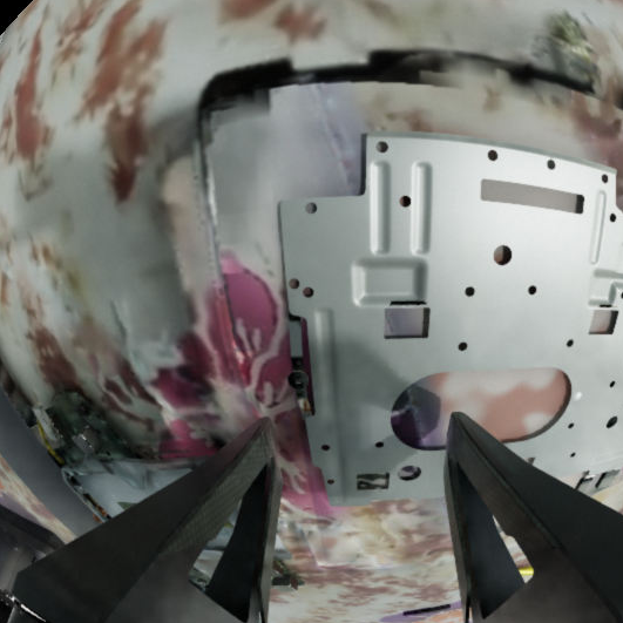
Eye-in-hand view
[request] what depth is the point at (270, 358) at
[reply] 97 mm.
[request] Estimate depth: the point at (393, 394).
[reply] 94 mm.
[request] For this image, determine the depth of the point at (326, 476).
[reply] 111 mm.
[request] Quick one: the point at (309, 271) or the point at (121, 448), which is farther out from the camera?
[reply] The point at (121, 448).
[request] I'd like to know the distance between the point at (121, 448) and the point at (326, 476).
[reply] 89 mm.
